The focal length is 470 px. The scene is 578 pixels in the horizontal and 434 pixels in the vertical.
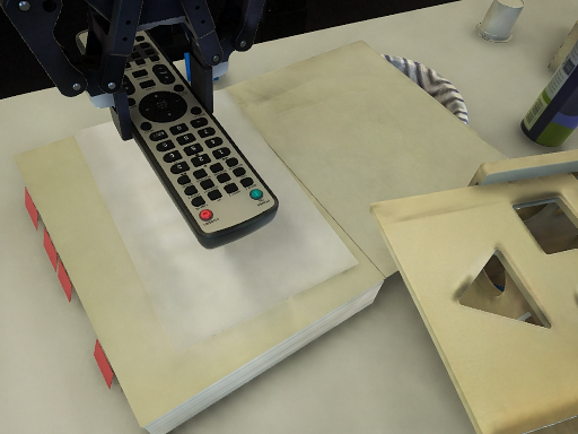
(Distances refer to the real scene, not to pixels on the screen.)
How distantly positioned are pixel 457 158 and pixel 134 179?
0.908 ft

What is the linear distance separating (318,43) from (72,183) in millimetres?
356

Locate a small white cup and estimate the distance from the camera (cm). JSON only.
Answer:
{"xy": [507, 18], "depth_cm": 60.8}

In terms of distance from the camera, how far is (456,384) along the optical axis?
20.4 cm

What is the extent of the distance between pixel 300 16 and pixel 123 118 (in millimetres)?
690

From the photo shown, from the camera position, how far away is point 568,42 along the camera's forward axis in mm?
573

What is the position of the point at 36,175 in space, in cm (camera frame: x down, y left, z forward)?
(-3.1, 19.3, 36.0)

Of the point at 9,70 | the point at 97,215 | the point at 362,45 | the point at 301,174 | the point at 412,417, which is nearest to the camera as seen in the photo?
the point at 412,417

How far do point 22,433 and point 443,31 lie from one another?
24.96 inches

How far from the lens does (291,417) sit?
0.31m

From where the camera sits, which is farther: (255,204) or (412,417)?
(412,417)

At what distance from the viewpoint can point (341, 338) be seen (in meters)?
0.35

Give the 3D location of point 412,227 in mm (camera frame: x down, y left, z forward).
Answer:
(6, -66, 250)

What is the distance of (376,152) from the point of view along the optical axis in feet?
1.36

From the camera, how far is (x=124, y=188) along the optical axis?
360mm

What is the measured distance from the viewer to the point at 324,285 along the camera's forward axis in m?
0.33

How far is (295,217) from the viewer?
1.177ft

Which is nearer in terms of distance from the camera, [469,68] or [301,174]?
[301,174]
